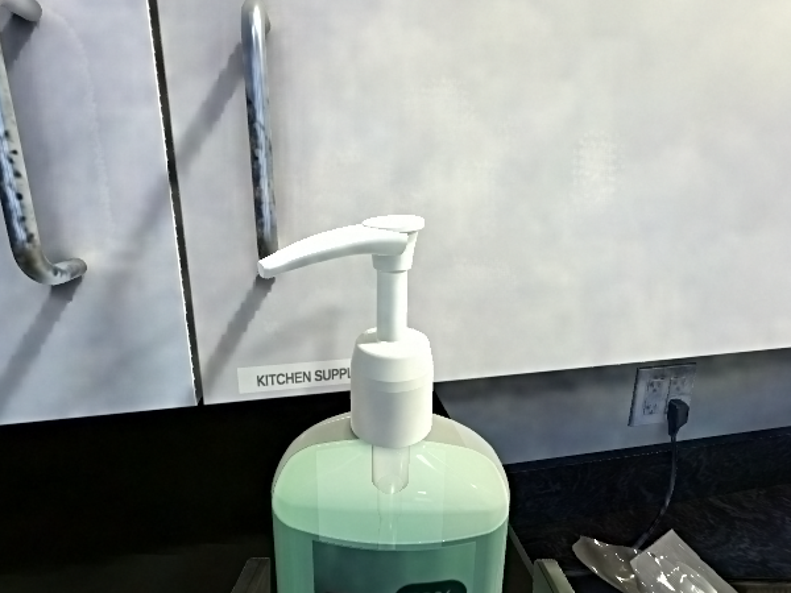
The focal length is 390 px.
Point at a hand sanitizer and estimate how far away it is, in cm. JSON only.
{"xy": [371, 581], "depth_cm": 10.9}
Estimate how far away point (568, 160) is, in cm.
20.3
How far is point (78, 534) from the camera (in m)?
0.245
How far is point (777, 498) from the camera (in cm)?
71.4
